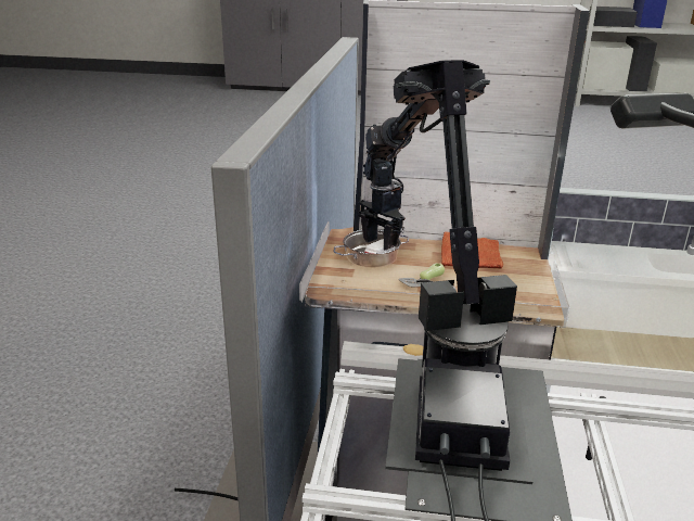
measured depth of the surface at (226, 375): 1.84 m.
the surface at (60, 314) or the surface at (605, 452) farther away: The surface at (60, 314).
camera proximity the surface at (593, 483) vs the surface at (182, 517): The surface at (593, 483).
line length the surface at (593, 483) to the surface at (60, 314): 1.65 m.
